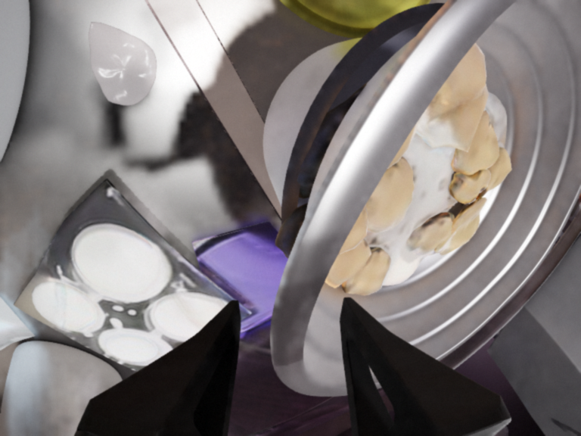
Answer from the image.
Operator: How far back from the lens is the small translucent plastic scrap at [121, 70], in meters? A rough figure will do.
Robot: around 0.20 meters
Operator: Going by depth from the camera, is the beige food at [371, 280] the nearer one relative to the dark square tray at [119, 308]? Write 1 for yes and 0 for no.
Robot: 1
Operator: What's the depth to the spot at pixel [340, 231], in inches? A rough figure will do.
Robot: around 3 inches
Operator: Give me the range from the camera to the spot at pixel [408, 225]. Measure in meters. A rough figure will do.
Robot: around 0.24 meters
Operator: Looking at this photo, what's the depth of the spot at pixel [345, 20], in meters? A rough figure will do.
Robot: around 0.25 meters
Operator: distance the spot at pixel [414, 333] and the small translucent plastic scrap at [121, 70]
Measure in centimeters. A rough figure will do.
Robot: around 40 centimeters
